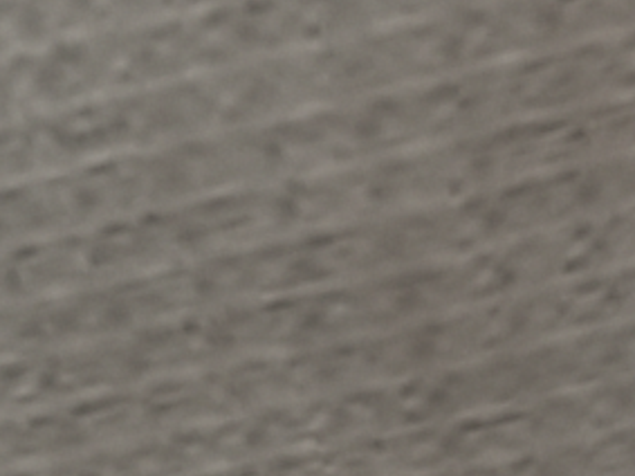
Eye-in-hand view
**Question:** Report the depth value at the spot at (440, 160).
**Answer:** approx. 220 millimeters

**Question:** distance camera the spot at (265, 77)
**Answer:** approx. 214 millimeters

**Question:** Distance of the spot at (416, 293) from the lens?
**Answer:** approx. 229 millimeters

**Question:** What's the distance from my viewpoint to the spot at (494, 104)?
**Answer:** approx. 217 millimeters

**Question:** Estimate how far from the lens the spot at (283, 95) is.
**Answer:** approx. 215 millimeters

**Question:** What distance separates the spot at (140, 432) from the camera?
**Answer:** approx. 238 millimeters

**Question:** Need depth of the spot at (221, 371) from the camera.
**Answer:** approx. 233 millimeters

